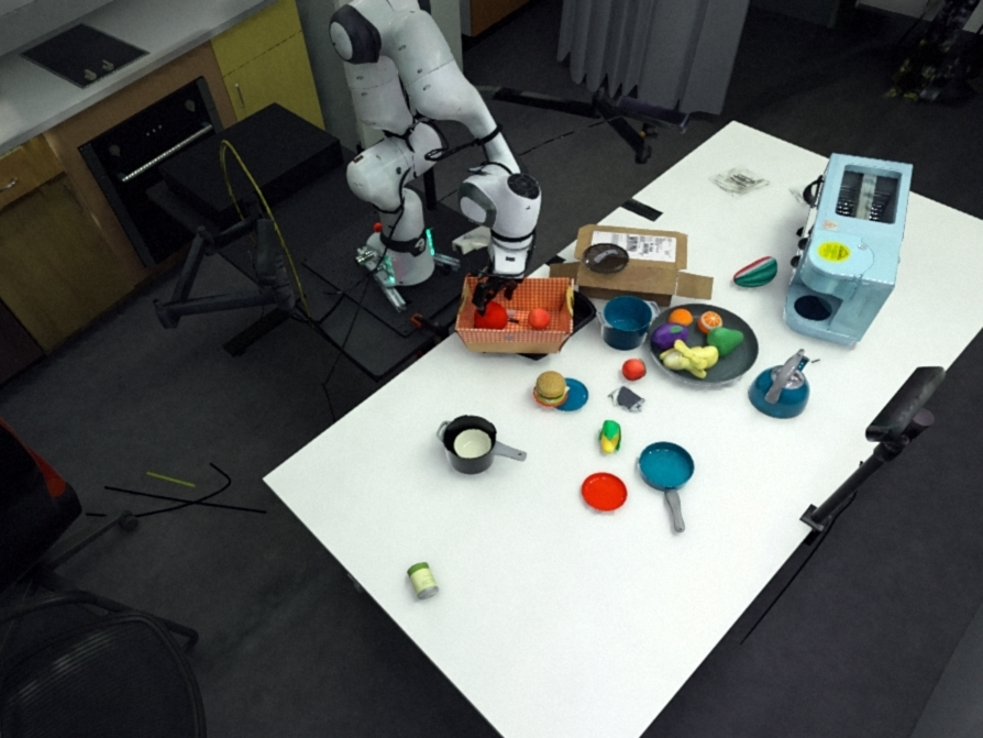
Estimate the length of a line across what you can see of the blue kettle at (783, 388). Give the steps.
Physical size: about 12.2 cm
Edges: (771, 366), (799, 414)
Size in pixels = sqrt((799 - 771)^2 + (414 - 366)^2) = 56 px
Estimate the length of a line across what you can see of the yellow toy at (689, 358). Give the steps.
Physical size: about 11.8 cm
Edges: (662, 353), (714, 363)
Size in pixels = sqrt((714 - 662)^2 + (363 - 353)^2) = 53 px
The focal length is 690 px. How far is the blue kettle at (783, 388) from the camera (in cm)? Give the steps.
Distance = focal length * physical size / size in pixels = 690 * 12.2 / 56 = 150.3 cm
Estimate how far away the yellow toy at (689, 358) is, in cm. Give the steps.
Distance = focal length * physical size / size in pixels = 690 * 11.8 / 53 = 153.6 cm
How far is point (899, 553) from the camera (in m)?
2.100
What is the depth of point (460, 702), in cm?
197.0
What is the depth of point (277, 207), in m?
2.200
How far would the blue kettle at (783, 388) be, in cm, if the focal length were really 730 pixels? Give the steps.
Distance = focal length * physical size / size in pixels = 730 * 12.2 / 56 = 159.0 cm
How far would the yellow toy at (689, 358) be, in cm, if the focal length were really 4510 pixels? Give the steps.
Distance = focal length * physical size / size in pixels = 4510 * 11.8 / 53 = 1004.1 cm
